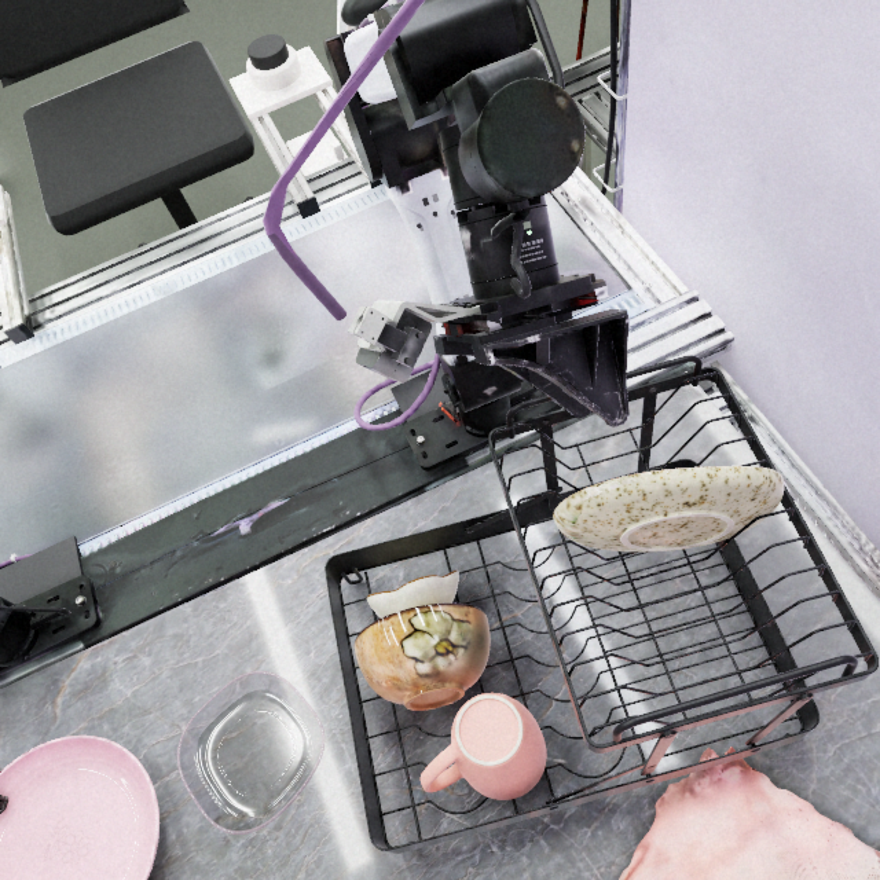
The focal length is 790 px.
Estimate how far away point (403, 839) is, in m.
0.742
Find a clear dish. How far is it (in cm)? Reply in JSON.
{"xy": [226, 766], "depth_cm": 79.7}
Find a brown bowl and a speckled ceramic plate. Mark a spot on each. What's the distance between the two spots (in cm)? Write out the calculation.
Brown bowl: pixel (413, 657), depth ≈ 69.4 cm
Speckled ceramic plate: pixel (597, 516), depth ≈ 56.6 cm
Gap across the image ≈ 19.4 cm
Depth gap = 69.4 - 56.6 = 12.8 cm
Distance = √(gap across the image² + depth gap²) = √(19.4² + 12.8²) = 23.2 cm
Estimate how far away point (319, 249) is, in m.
1.162
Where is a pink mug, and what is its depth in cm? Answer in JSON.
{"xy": [513, 736], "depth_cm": 65.1}
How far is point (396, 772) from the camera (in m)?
0.774
